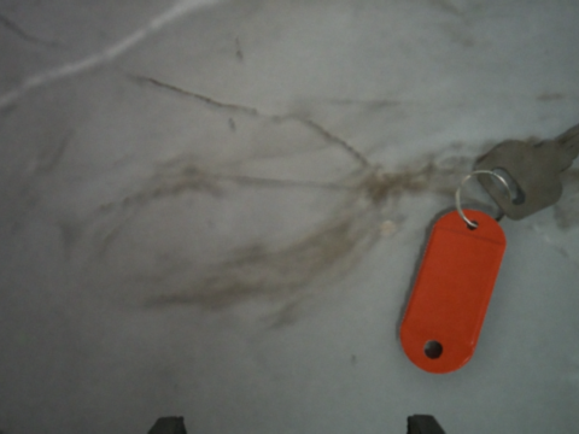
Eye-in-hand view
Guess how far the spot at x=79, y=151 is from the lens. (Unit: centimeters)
21.0
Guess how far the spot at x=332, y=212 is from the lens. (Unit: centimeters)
18.9
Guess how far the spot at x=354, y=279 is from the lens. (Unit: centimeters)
18.3
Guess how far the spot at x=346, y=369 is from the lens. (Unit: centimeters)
17.6
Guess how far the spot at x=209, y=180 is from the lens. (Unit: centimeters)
19.9
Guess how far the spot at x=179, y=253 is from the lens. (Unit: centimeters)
19.4
